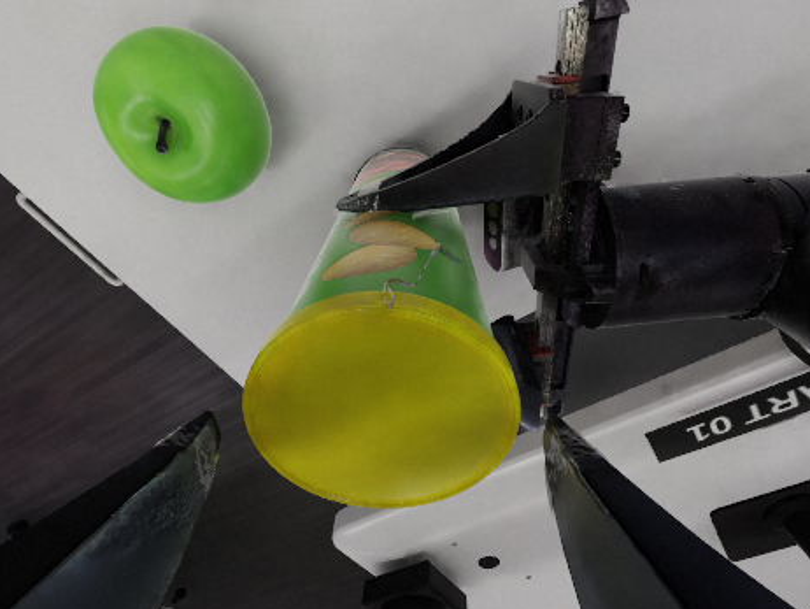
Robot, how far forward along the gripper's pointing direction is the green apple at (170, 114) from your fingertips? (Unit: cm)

13.7 cm

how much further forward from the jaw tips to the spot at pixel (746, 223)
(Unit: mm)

64 mm

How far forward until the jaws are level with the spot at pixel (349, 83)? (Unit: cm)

20.5 cm

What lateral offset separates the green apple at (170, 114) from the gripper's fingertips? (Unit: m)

0.105 m to the left

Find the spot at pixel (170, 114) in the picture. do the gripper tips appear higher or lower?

lower

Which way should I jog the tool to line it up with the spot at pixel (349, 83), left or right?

left

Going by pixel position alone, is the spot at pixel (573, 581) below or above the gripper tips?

below

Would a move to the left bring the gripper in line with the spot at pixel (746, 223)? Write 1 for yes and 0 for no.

0

